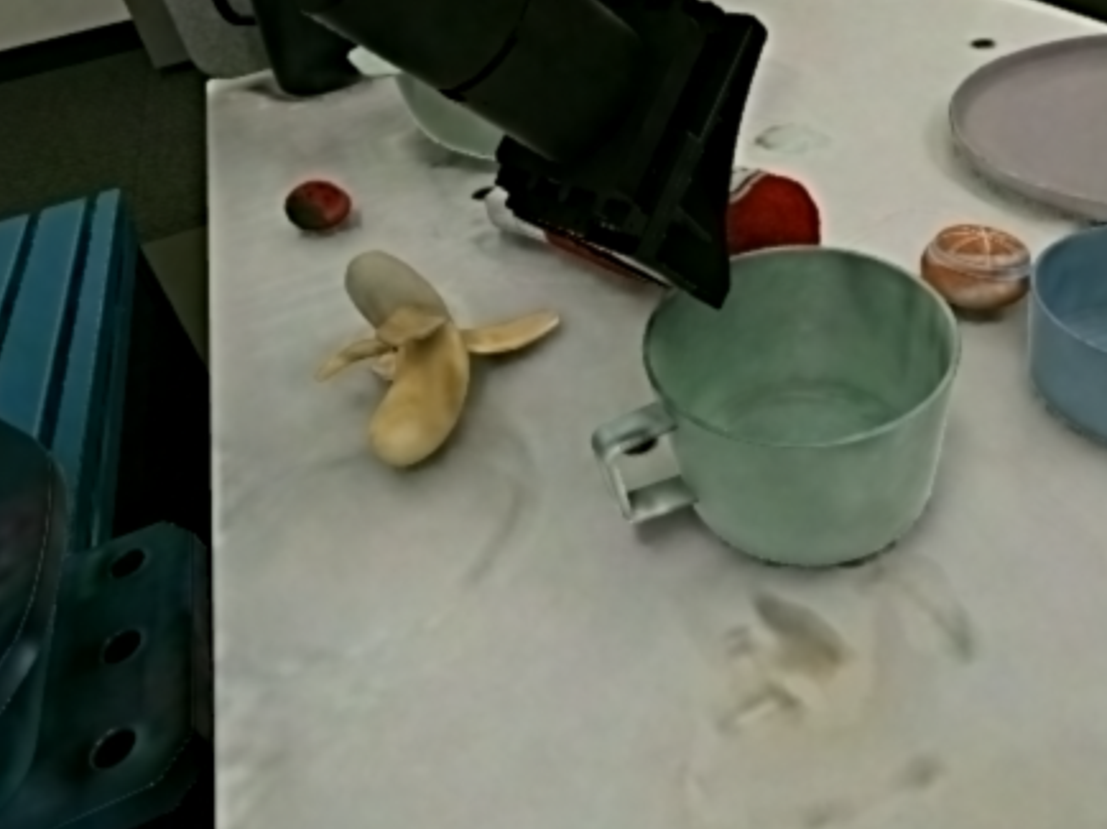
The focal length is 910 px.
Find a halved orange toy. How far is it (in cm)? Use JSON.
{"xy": [980, 276], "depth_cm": 46.9}
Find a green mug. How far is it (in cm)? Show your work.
Location: (799, 432)
Opposite edges: (738, 548), (821, 245)
Span in the image = √((821 - 738)² + (548 - 245)²) = 314 px
Actual span ≈ 14.1 cm
Distance = focal length · actual span / span in the image = 910 · 14.1 / 314 = 40.9 cm
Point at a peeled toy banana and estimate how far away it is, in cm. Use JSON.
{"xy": [417, 396], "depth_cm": 44.6}
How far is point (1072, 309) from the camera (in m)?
0.467
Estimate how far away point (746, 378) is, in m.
0.449
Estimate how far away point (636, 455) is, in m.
0.442
